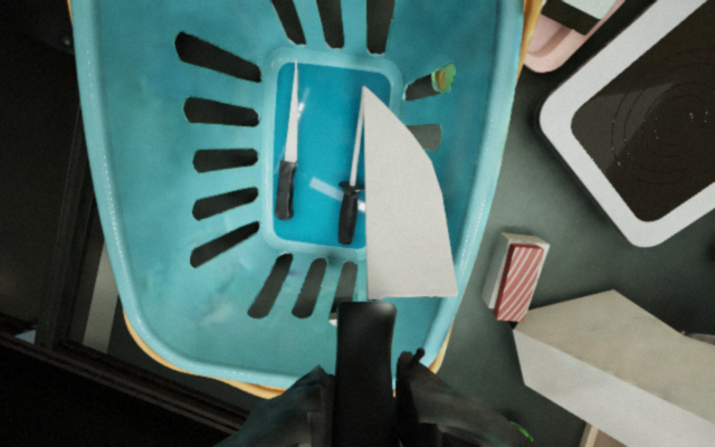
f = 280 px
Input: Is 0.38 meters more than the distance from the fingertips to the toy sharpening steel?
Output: yes
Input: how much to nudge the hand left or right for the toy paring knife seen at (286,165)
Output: For the toy paring knife seen at (286,165): 0.063 meters left.
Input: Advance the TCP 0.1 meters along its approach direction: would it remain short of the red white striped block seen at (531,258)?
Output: yes
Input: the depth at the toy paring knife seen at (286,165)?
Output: Roughly 0.242 meters.
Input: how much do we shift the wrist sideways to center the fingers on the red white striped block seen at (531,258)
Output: 0.145 meters right, approximately.
